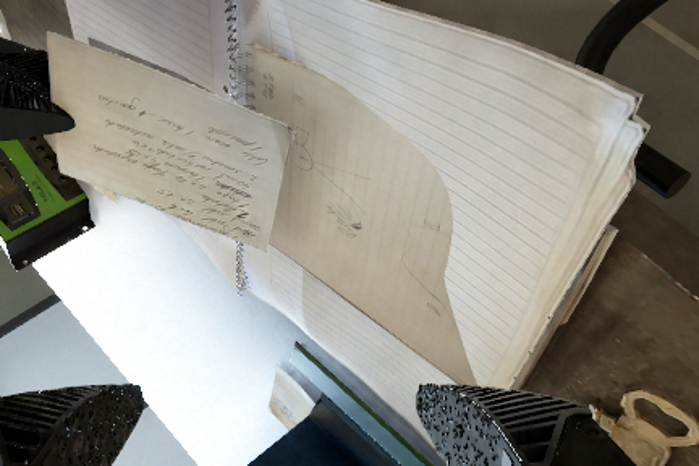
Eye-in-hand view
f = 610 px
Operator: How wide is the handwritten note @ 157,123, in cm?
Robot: Somewhere near 14.7 cm.
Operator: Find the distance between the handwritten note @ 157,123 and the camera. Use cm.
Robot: Depth: 35.1 cm.
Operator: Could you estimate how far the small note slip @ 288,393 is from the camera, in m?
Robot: The depth is 0.592 m.
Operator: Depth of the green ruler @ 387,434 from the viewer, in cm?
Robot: I'd estimate 48.9 cm.
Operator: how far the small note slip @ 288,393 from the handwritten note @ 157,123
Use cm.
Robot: Around 33.5 cm.
